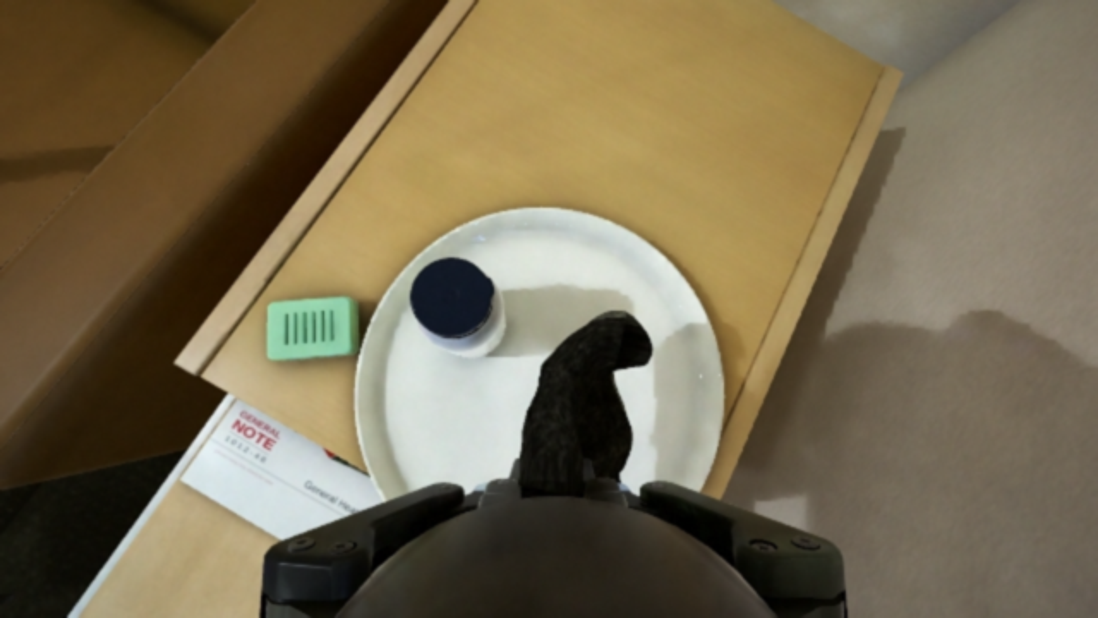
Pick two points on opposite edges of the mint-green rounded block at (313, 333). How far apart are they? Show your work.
Actual size ≈ 4.2 cm
Edges: (313, 298), (313, 358)
Size in the image = 358 - 298 = 60 px
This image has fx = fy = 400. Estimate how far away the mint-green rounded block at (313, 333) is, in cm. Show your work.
Distance from the camera = focal length * actual size / size in the image = 400 * 4.2 / 60 = 28.0 cm
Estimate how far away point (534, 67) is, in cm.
34.8
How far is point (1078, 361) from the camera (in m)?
0.229
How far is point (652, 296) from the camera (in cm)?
31.6
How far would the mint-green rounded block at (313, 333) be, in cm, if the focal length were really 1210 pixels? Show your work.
Distance from the camera = focal length * actual size / size in the image = 1210 * 4.2 / 60 = 84.7 cm
